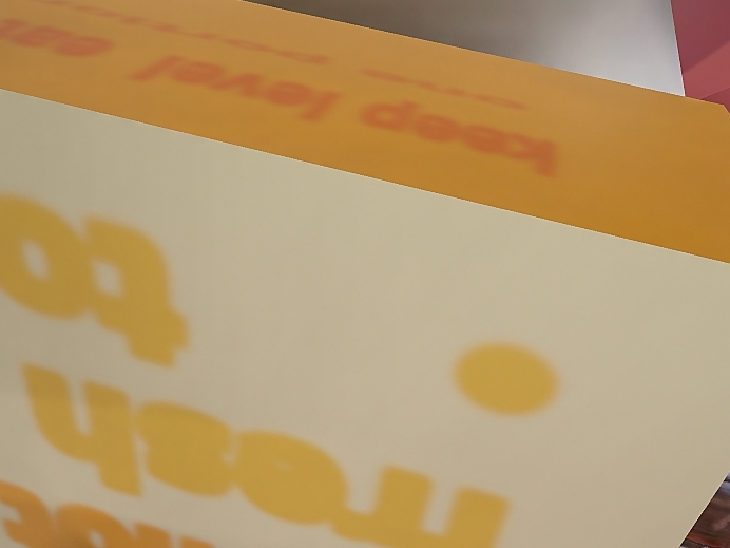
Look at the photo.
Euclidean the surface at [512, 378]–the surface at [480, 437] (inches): 0.4
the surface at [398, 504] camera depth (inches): 3.5
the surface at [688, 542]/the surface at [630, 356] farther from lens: surface at [688, 542]
